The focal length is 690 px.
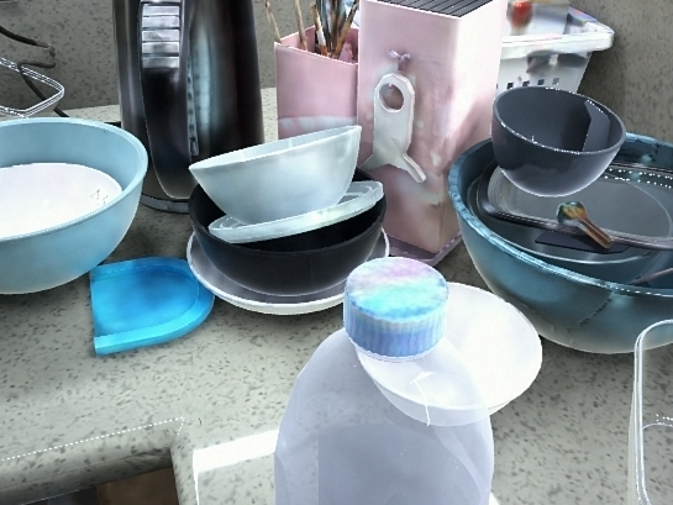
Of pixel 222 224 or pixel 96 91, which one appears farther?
pixel 96 91

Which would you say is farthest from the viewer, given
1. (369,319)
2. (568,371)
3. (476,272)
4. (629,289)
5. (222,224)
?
(476,272)

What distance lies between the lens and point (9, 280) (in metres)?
0.545

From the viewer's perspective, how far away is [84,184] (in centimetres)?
67.6

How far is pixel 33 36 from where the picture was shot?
34.20 inches

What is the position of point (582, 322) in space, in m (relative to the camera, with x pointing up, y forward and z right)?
(-0.050, 0.490, 0.174)

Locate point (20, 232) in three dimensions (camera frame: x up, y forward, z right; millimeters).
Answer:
(19, 665, -301)

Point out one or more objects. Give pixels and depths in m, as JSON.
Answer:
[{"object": "light blue bowl", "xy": [48, 263], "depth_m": 0.543}, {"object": "small dark grey container", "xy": [550, 131], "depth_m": 0.615}]

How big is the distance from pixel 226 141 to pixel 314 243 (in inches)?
5.62

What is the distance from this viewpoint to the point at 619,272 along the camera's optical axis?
515mm

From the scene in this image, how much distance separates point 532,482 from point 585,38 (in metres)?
0.569

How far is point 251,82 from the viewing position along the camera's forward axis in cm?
69.1

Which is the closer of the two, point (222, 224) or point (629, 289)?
point (629, 289)

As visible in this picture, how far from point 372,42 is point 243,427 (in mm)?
331

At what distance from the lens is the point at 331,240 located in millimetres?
653

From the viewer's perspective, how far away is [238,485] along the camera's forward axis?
45.2 centimetres

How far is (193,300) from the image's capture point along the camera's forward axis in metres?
0.601

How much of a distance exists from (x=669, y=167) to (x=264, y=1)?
0.402 metres
